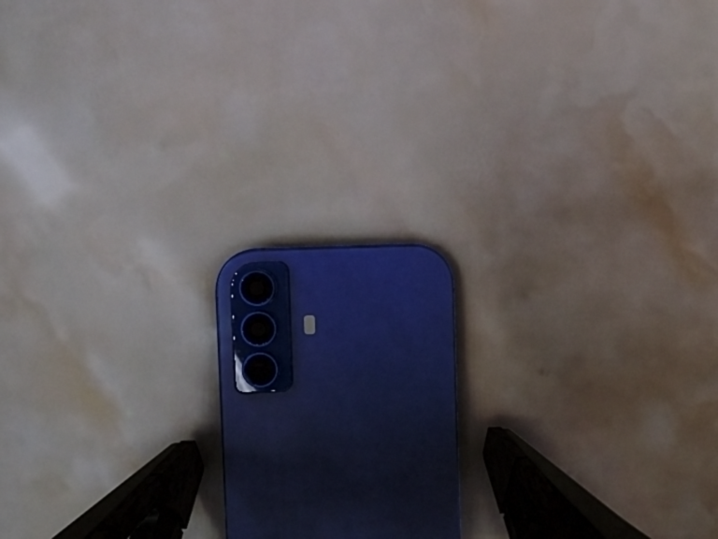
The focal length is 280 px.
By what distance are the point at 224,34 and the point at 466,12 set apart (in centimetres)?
7.8

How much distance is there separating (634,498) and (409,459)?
0.083 metres

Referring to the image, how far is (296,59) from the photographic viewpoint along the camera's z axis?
0.295ft

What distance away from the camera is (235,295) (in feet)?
0.264

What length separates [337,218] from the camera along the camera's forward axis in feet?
0.299

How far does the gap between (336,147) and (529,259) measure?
2.91 inches

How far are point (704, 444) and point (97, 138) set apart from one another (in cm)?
22.5

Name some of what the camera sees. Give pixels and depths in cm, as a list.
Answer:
- blue phone (345, 415): 8.4 cm

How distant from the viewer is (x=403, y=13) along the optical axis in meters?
0.091

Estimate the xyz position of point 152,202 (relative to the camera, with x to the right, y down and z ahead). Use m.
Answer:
(-0.066, -0.021, 0.089)

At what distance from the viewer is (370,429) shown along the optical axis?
8.4 centimetres

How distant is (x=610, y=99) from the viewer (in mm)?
93

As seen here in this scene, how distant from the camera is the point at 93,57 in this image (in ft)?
0.289

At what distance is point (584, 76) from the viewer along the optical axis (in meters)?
0.093

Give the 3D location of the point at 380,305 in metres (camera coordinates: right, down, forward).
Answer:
(0.006, 0.011, 0.084)
